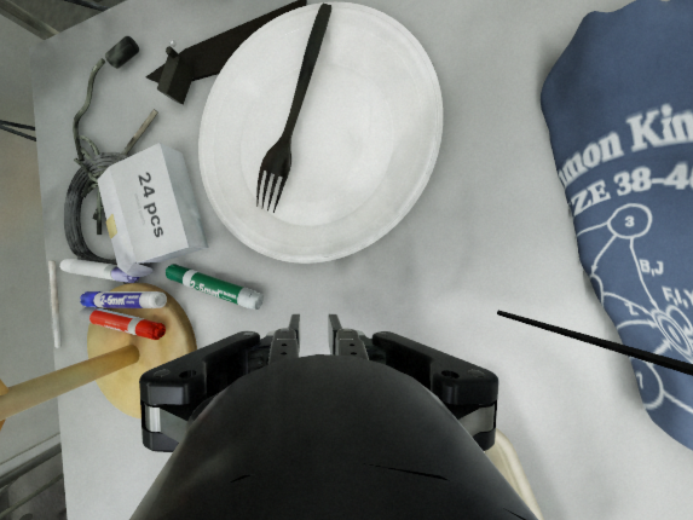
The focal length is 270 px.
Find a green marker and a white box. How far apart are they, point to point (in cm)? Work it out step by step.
Green marker: at (223, 287), depth ≈ 28.3 cm
White box: at (174, 227), depth ≈ 28.3 cm
Difference in the image plane ≈ 8.0 cm
Depth difference = 28.3 − 28.3 = 0.0 cm
Total distance = √(difference in the image plane² + depth difference²) = √(8.0² + 0.0²) = 8.0 cm
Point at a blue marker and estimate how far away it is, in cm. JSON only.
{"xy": [148, 301], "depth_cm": 29.4}
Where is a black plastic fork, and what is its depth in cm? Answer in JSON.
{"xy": [275, 162], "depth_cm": 25.8}
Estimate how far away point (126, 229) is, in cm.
30.4
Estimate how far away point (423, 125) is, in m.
0.216
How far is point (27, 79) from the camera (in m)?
0.831
